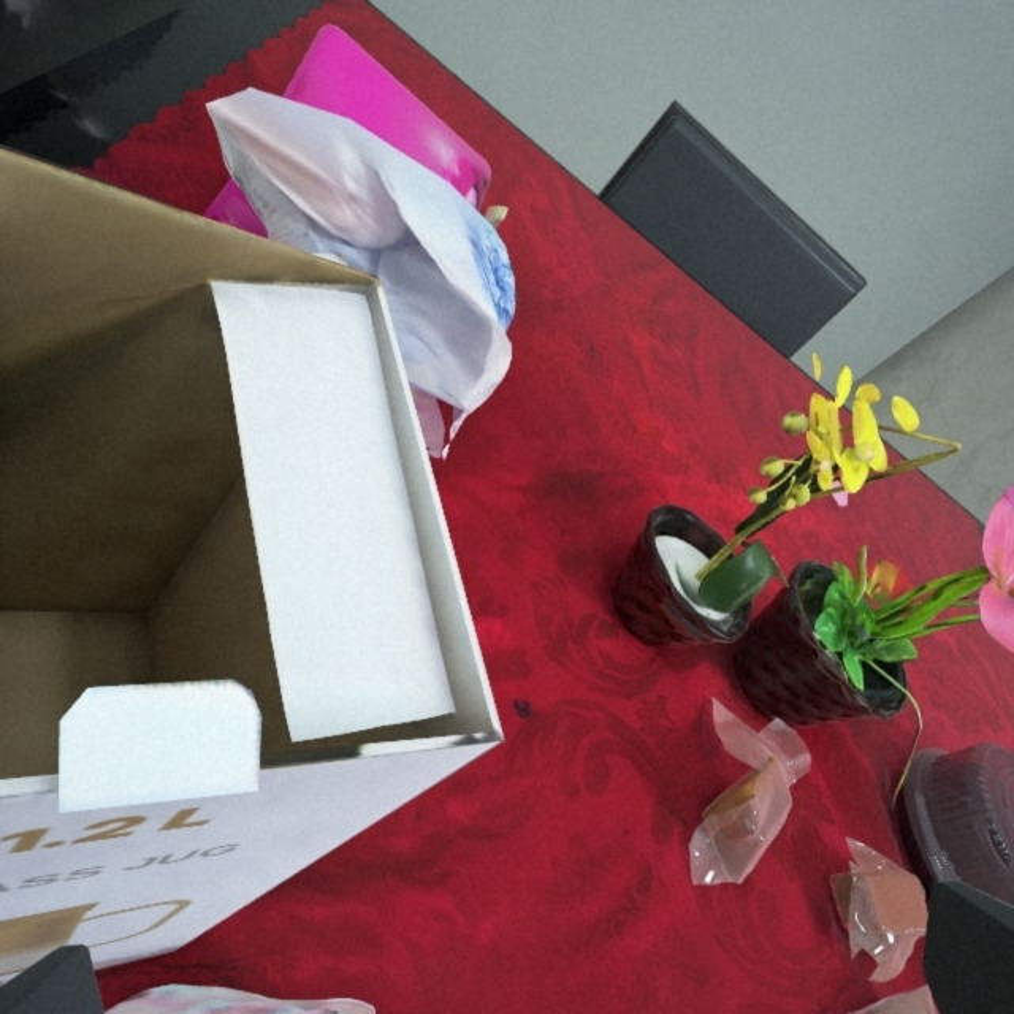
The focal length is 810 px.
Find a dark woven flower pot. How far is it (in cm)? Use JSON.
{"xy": [810, 645], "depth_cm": 64.1}
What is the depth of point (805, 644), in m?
0.645
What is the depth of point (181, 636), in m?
0.378
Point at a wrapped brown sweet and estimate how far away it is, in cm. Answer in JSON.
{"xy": [748, 831], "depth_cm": 54.3}
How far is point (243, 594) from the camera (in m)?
0.330
